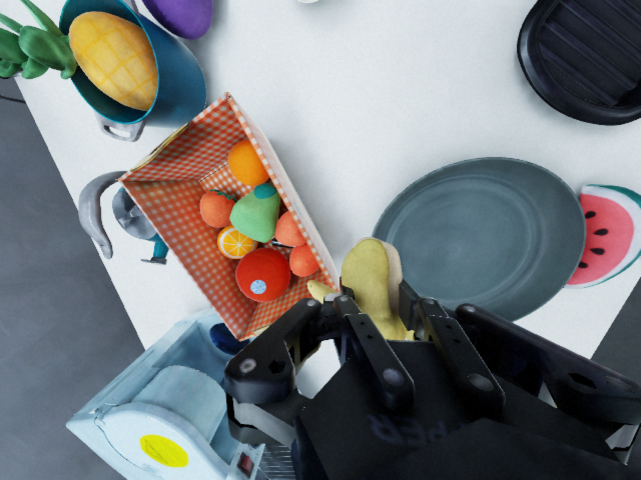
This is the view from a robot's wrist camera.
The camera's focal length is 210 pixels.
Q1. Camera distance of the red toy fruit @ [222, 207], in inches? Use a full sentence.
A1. The depth of the red toy fruit @ [222, 207] is 11.3 inches.

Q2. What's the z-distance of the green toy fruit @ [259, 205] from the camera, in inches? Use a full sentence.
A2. The green toy fruit @ [259, 205] has a depth from the camera of 10.8 inches.

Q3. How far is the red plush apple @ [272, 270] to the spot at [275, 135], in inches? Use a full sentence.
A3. The Euclidean distance from the red plush apple @ [272, 270] to the spot at [275, 135] measures 7.5 inches.

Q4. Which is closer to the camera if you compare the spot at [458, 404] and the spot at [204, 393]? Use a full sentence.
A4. Between the spot at [458, 404] and the spot at [204, 393], the one closer to the camera is the spot at [458, 404].

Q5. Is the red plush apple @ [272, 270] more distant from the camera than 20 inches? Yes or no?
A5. no

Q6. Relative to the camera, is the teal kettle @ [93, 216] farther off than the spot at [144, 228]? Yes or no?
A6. no

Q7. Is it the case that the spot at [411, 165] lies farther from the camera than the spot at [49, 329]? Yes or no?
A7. no

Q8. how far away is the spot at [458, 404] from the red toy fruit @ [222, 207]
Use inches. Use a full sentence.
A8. Measured in 3D, the distance from the red toy fruit @ [222, 207] to the spot at [458, 404] is 11.8 inches.

